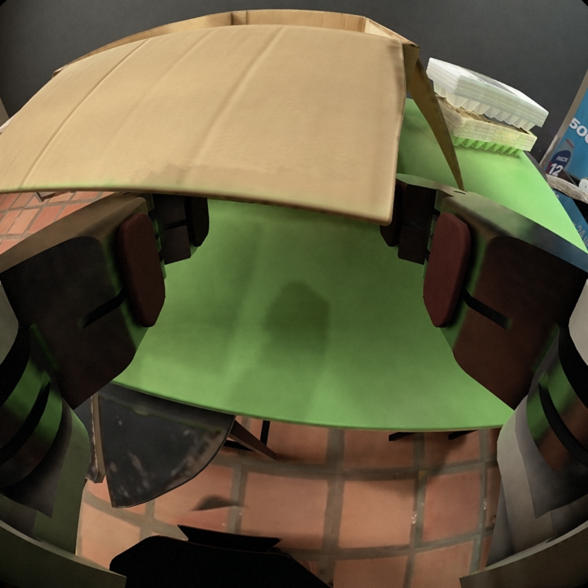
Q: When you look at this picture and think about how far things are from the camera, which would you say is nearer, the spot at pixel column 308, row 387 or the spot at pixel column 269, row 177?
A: It's the spot at pixel column 269, row 177.
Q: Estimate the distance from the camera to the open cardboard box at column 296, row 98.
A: Depth: 9.1 centimetres.
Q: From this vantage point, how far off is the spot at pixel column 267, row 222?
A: It's roughly 25.9 centimetres from the lens.
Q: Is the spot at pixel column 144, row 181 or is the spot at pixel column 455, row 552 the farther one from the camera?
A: It's the spot at pixel column 455, row 552.
